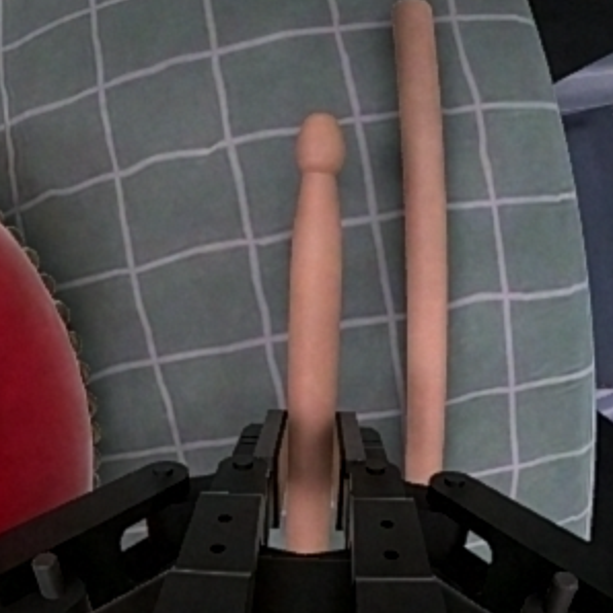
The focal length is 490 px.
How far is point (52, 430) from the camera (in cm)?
13.2
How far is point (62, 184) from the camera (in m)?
0.170
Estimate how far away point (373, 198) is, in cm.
17.4
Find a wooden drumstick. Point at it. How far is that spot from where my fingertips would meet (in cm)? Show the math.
Where the fingertips would meet: pixel (311, 447), depth: about 15.1 cm
Wooden drumstick: pixel (309, 336), depth: about 13.7 cm
Forward = object depth - fingertip depth = 13.7 - 15.1 = -1.4 cm
Right of the fingertips: about 0.0 cm
Down from the fingertips: about -3.4 cm
Total distance = sqrt(forward^2 + right^2 + down^2) = sqrt((-1.4)^2 + 0.0^2 + (-3.4)^2) = 3.7 cm
